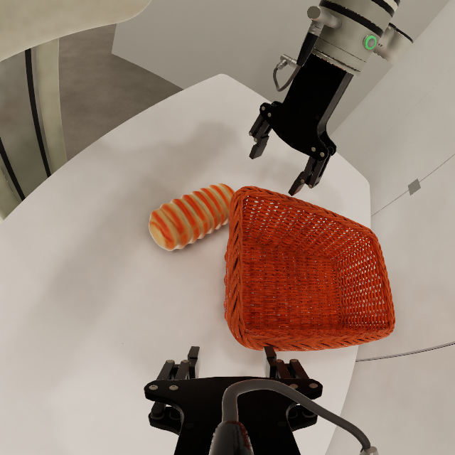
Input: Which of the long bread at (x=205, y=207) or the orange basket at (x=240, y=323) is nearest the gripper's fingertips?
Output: The orange basket, it's closer.
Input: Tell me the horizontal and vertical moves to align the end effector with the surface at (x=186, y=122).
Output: It needs 8.7 centimeters left and 34.5 centimeters up.
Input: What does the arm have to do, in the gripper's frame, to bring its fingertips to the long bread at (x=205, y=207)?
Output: It's 3.2 centimeters left, 14.1 centimeters up and 13.9 centimeters forward.
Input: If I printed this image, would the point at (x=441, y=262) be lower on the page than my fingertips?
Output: No.
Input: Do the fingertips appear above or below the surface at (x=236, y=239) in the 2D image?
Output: In the 2D image, the fingertips are below the surface at (x=236, y=239).
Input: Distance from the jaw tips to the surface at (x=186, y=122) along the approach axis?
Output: The surface at (x=186, y=122): 25.2 centimeters.
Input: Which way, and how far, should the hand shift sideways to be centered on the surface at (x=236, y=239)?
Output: Around 0.6 centimeters right.
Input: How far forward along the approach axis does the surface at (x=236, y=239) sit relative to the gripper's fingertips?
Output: Roughly 7.3 centimeters ahead of the tips.
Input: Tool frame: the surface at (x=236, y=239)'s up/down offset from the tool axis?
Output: Jog 9.5 centimeters up.
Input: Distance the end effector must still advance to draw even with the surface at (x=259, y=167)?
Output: Roughly 28.2 centimeters.
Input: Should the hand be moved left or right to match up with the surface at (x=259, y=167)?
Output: Should be right.
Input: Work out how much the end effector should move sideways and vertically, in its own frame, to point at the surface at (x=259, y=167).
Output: Aligning the claw with the surface at (x=259, y=167) in the gripper frame takes 6.3 centimeters right and 25.4 centimeters up.
